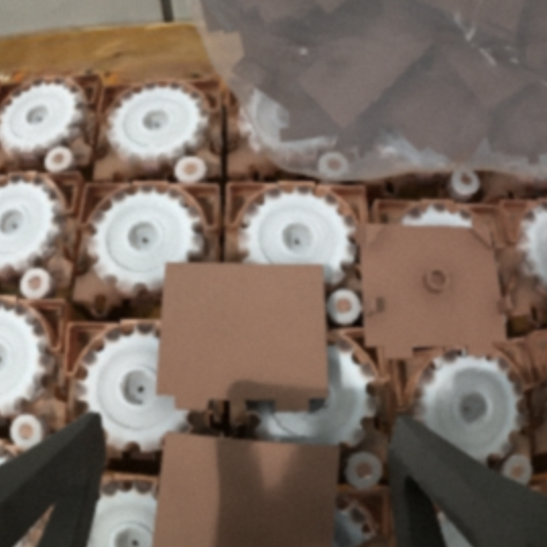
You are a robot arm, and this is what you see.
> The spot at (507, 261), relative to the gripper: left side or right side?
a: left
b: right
b
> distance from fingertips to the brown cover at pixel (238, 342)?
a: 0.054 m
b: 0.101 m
a
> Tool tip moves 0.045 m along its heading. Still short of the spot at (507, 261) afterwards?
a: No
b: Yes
b
